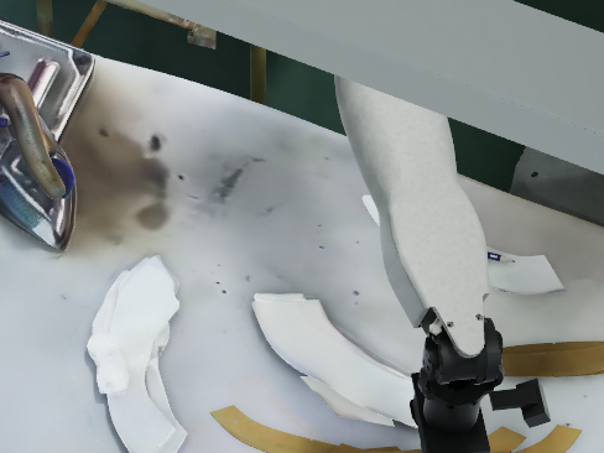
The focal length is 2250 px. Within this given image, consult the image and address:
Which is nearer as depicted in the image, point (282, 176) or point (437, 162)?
point (437, 162)

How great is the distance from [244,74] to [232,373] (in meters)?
1.296

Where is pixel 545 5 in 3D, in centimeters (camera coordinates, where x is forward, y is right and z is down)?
(385.0, 41.5, -37.7)

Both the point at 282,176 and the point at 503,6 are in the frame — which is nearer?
the point at 503,6

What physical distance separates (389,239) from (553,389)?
367mm

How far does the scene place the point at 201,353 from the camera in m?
2.524

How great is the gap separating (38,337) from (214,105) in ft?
1.250

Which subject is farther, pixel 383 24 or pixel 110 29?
pixel 110 29

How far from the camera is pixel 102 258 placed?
2585mm

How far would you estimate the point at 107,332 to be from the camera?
99.39 inches

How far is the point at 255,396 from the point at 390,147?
15.00 inches

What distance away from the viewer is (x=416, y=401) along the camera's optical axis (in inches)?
93.23

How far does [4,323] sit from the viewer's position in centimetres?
253.0

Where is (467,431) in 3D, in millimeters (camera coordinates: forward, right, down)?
(2345, 172, 213)

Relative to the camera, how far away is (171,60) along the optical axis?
374.9 centimetres

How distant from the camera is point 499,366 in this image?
227.3 centimetres

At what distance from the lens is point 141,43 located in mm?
3765
